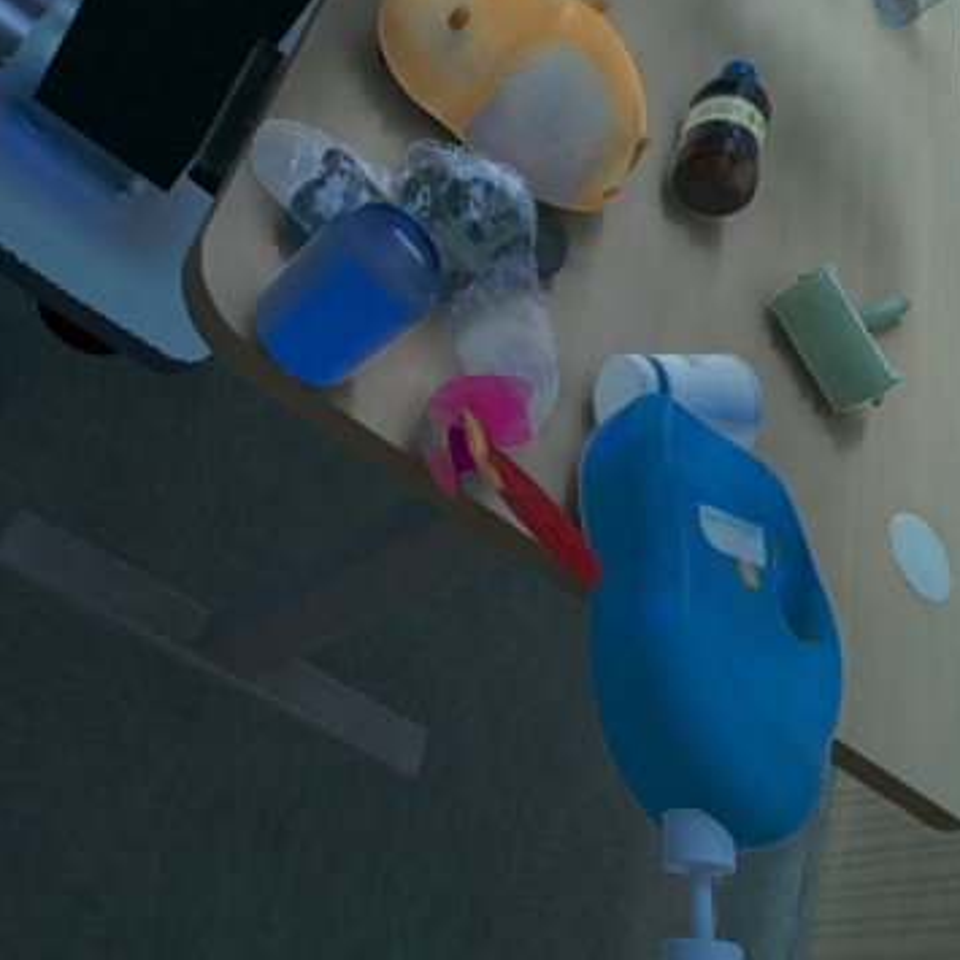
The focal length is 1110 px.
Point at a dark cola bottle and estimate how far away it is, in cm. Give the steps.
Location: (726, 155)
Edge pixels: (681, 138), (759, 153)
Size in pixels = √((759 − 681)² + (153 − 138)²) = 79 px
Physical size ≈ 5.7 cm
Distance from the camera = focal length × physical size ÷ size in pixels = 1110 × 5.7 ÷ 79 = 80.1 cm
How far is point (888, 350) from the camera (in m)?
0.942
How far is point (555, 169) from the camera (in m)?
0.699
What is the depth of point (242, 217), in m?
0.597
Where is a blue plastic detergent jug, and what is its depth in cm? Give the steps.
Location: (699, 544)
Edge pixels: (700, 419), (726, 830)
Size in pixels = √((726 − 700)² + (830 − 419)²) = 412 px
Physical size ≈ 21.9 cm
Distance from the camera = focal length × physical size ÷ size in pixels = 1110 × 21.9 ÷ 412 = 59.0 cm
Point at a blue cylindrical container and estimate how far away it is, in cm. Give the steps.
Location: (333, 339)
Edge pixels: (281, 364), (421, 224)
Size in pixels = √((421 − 281)² + (364 − 224)²) = 198 px
Physical size ≈ 9.8 cm
Distance from the camera = focal length × physical size ÷ size in pixels = 1110 × 9.8 ÷ 198 = 54.9 cm
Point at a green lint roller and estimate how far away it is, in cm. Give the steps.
Location: (804, 304)
Edge pixels: (819, 269), (891, 389)
Size in pixels = √((891 − 819)² + (389 − 269)²) = 140 px
Physical size ≈ 10.2 cm
Distance from the camera = focal length × physical size ÷ size in pixels = 1110 × 10.2 ÷ 140 = 80.9 cm
